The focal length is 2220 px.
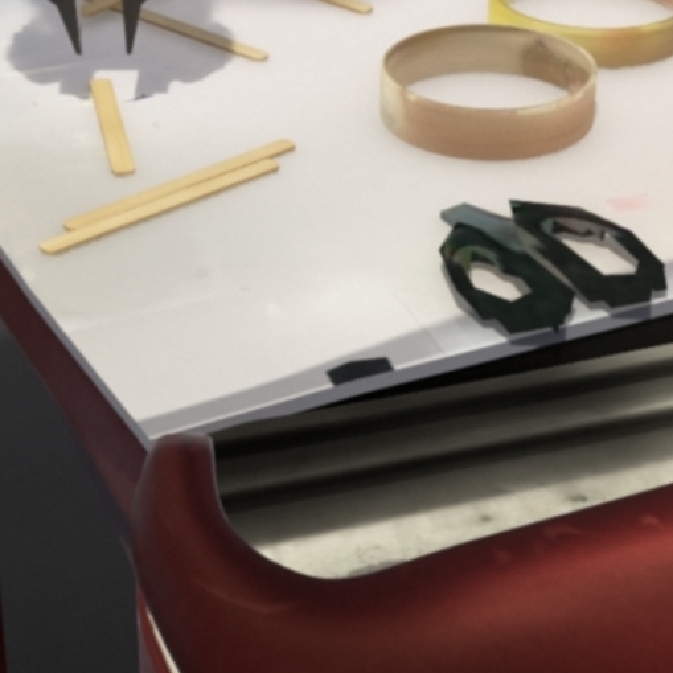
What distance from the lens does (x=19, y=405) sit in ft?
6.669

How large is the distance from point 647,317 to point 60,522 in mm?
1136

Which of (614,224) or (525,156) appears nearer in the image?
(614,224)

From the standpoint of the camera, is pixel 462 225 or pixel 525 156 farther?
pixel 525 156

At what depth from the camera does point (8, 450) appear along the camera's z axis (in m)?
1.970

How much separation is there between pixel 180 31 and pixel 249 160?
136 millimetres

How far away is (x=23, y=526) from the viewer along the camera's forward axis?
187.2 centimetres

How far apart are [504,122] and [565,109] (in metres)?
0.027

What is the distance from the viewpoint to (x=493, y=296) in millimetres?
789

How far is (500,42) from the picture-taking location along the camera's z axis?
968 mm

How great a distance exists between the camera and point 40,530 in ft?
6.126

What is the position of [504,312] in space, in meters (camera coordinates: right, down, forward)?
(0.059, -0.008, 0.779)

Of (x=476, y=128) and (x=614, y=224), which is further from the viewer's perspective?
(x=476, y=128)

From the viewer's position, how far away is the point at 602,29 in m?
0.971

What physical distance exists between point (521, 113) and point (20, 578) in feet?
3.341

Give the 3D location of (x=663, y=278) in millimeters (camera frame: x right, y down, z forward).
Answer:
(118, -21, 805)

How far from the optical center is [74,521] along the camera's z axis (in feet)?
6.164
